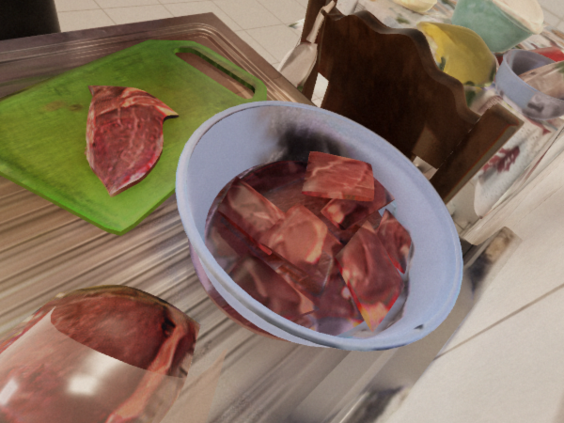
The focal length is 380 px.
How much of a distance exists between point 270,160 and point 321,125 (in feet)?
0.213

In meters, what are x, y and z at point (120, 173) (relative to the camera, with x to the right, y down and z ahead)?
(-0.147, -0.035, 0.360)

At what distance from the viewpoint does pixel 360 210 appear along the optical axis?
1.187 feet

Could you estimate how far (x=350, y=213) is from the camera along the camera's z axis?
356 millimetres

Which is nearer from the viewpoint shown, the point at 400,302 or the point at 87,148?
the point at 400,302

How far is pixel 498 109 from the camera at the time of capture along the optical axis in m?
0.451

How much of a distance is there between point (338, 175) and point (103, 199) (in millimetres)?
216

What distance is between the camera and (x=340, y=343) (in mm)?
239

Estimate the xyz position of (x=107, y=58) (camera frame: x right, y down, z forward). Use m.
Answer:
(-0.209, -0.185, 0.469)

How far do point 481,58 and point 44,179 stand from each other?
1.064 metres

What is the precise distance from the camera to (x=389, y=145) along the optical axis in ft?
1.284

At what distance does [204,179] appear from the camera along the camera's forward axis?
338mm

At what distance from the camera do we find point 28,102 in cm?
39.9

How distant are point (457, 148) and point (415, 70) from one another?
0.121 metres

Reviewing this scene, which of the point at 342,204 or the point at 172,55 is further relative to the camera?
the point at 172,55

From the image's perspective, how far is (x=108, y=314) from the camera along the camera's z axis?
27.4 centimetres

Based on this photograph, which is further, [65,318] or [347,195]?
[347,195]
